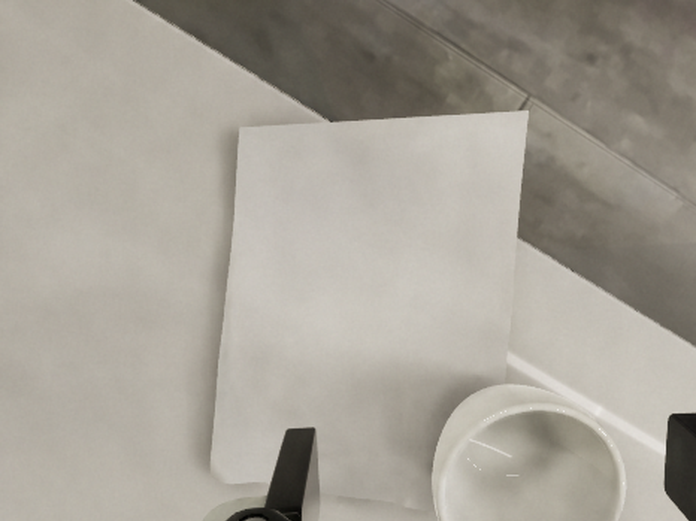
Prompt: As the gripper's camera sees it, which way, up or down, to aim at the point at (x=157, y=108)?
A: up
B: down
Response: A

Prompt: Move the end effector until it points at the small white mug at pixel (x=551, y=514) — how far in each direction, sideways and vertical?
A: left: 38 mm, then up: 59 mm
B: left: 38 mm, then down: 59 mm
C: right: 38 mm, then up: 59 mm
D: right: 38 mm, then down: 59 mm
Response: D

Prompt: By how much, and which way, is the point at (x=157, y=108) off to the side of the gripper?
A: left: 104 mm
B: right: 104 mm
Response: A

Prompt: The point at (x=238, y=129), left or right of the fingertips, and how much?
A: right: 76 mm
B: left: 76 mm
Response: B

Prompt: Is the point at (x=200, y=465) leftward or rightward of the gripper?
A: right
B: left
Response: B

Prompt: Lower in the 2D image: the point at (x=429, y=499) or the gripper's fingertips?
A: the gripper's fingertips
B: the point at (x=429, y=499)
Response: B

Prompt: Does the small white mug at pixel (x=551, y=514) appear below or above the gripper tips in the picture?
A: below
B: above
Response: A

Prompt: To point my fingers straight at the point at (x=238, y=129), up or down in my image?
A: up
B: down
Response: A

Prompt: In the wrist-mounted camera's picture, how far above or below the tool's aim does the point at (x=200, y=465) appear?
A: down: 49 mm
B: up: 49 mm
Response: A

